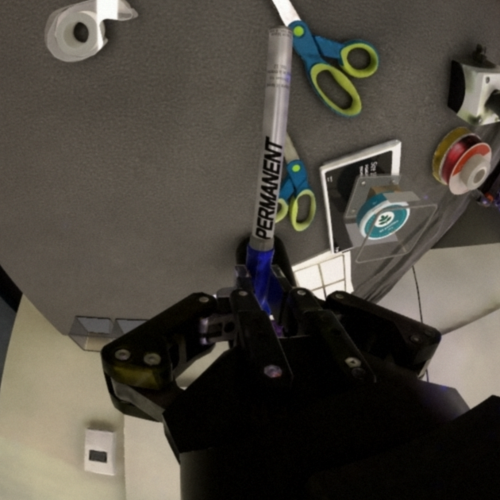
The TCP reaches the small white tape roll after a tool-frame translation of 0.12 m to the left, 0.21 m up and 0.04 m forward.
